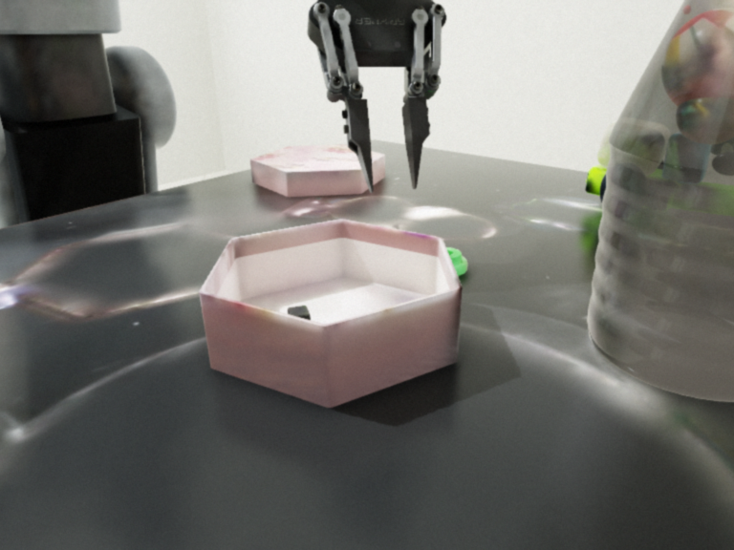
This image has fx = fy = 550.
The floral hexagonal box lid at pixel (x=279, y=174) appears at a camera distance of 23.4 inches.
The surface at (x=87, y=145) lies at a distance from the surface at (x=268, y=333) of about 22.2 inches.
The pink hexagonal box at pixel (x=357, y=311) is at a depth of 13.8 inches.
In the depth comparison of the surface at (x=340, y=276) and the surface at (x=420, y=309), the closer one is the surface at (x=420, y=309).
